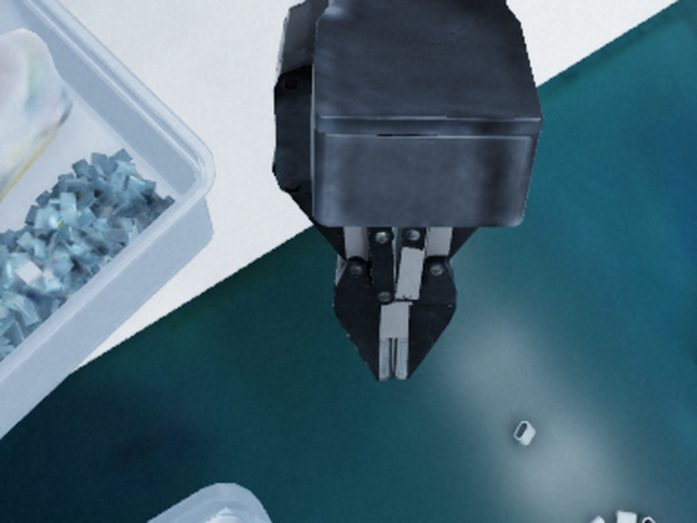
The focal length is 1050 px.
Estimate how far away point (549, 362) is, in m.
0.570
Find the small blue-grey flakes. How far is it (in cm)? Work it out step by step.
Position in the image: (48, 251)
Edge pixels: (38, 231), (38, 297)
Size in pixels = 297 - 231 = 66 px
Physical size: about 3.6 cm
Distance = focal length * physical size / size in pixels = 1050 * 3.6 / 66 = 57.3 cm
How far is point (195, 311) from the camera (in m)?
0.576
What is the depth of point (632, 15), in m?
0.620
